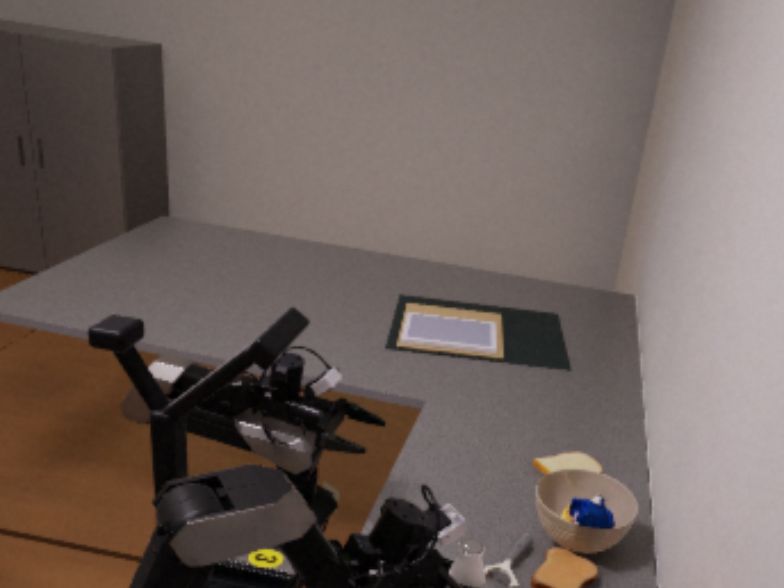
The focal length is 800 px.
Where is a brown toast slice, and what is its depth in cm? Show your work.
Position in the image: (557, 577)
Opposite edges: (540, 567), (597, 578)
Apparent size = sqrt((597 - 540)^2 + (578 - 567)^2) = 58 px
Physical size ≈ 10.0 cm
Depth = focal length * physical size / apparent size = 800 * 10.0 / 58 = 137.9 cm
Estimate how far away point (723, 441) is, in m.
1.15
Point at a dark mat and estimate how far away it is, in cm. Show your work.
Position in the image: (525, 340)
Opposite edges: (392, 321), (565, 342)
Apparent size = sqrt((565 - 392)^2 + (342 - 321)^2) = 174 px
Physical size ≈ 52.1 cm
Depth = focal length * physical size / apparent size = 800 * 52.1 / 174 = 239.5 cm
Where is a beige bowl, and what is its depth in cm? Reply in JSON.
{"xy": [552, 507], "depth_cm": 156.3}
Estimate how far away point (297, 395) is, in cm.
144.0
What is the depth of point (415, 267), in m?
2.85
